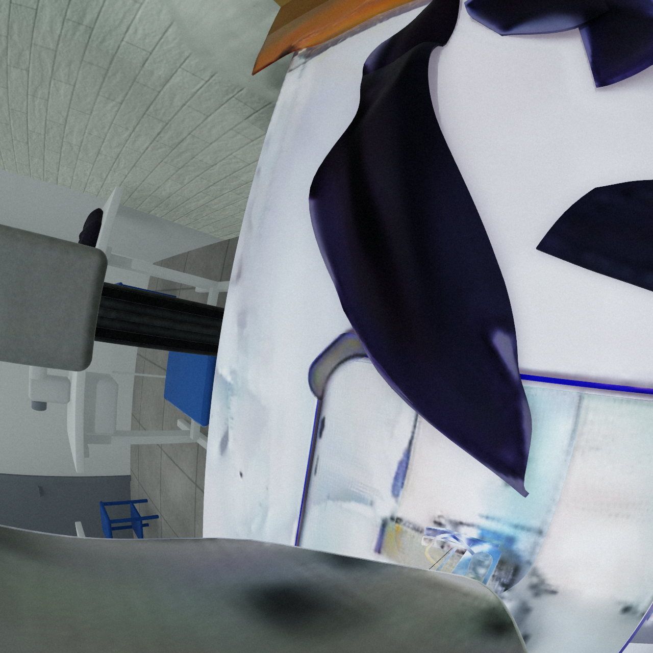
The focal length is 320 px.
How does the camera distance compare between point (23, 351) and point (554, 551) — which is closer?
point (554, 551)

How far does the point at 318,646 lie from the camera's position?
0.096 ft

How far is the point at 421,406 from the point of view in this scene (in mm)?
116

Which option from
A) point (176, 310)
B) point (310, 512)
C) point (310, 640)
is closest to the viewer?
point (310, 640)

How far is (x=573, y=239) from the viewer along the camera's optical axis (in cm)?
8.9

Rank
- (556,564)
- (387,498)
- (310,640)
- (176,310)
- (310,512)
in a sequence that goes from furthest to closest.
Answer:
(176,310) → (310,512) → (387,498) → (556,564) → (310,640)

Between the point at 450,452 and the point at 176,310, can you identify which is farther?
the point at 176,310

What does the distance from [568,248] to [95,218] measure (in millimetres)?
1559

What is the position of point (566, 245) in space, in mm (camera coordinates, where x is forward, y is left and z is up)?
(91, -87, 29)

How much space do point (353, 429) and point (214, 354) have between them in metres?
0.540

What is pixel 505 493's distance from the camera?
0.094m

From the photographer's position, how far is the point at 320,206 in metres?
0.162

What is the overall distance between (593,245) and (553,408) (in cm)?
6.0

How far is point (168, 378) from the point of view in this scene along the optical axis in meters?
0.992

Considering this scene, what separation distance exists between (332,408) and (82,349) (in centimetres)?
36.5

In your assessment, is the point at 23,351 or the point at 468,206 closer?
the point at 468,206

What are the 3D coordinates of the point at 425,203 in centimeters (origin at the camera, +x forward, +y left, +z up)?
(11.5, -3.9, 4.8)

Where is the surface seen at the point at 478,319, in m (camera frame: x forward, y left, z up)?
(0.100, -0.051, 0.003)

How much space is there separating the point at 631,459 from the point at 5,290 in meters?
0.526

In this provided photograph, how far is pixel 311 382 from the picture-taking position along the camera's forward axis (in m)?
0.165

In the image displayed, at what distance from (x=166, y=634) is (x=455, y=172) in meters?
0.154

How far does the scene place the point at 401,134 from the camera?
12.5 cm

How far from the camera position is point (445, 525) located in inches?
4.17
